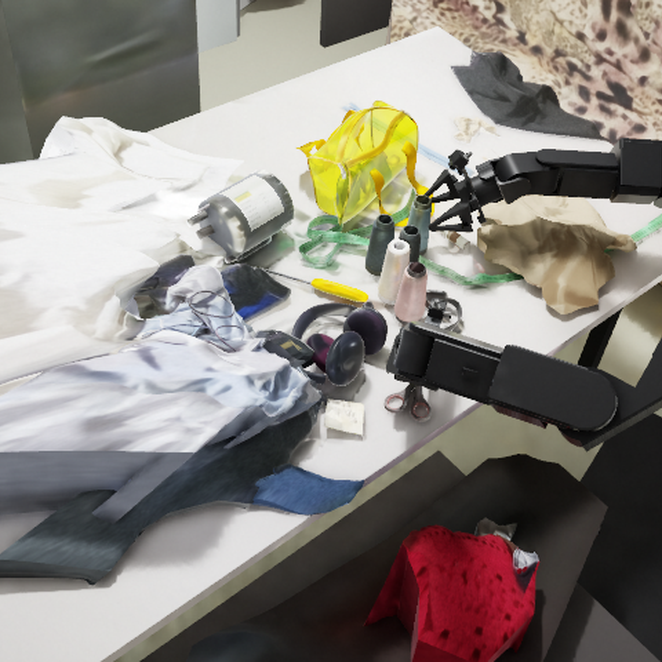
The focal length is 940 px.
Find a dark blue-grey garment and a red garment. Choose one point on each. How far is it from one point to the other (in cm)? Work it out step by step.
Dark blue-grey garment: pixel (265, 484), depth ≈ 139.2 cm
Red garment: pixel (457, 578), depth ≈ 151.0 cm
Gap across the image ≈ 33.3 cm
Depth gap = 151.0 - 139.2 = 11.8 cm
Distance = sqrt(gap across the image^2 + depth gap^2) = sqrt(33.3^2 + 11.8^2) = 35.3 cm
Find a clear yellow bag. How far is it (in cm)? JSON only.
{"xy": [371, 133], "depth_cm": 195.5}
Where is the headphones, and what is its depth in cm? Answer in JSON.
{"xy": [333, 362], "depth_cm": 150.0}
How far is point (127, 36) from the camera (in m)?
2.311
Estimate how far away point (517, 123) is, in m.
2.138
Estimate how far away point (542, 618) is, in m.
1.631
